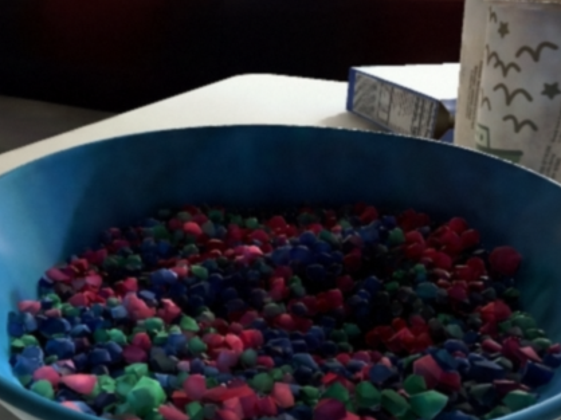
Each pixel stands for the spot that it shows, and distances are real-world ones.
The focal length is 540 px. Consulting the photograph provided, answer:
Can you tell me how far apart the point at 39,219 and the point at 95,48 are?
4.813ft

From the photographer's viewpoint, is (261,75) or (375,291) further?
(261,75)

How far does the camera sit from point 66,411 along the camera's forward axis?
0.247 feet

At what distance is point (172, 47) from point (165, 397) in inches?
54.83

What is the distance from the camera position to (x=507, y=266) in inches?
6.59

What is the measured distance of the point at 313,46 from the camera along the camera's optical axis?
1267 millimetres

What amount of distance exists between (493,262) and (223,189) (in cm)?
10.7

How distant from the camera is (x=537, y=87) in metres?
0.224

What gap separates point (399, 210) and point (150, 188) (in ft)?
0.318

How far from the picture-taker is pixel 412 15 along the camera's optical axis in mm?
1178

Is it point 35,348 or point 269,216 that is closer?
point 35,348

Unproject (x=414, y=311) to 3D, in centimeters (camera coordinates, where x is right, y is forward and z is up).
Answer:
(4.1, 16.5, -3.2)

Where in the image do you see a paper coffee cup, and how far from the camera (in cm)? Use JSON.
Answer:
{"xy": [546, 112], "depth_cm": 22.5}

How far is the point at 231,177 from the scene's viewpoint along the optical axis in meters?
0.225

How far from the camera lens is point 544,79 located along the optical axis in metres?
0.221

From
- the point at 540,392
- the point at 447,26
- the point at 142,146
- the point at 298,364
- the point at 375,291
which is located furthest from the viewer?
the point at 447,26

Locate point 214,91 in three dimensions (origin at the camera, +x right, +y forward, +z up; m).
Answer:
(-0.074, 0.612, 0.128)

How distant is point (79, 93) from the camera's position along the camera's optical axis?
1.555 metres
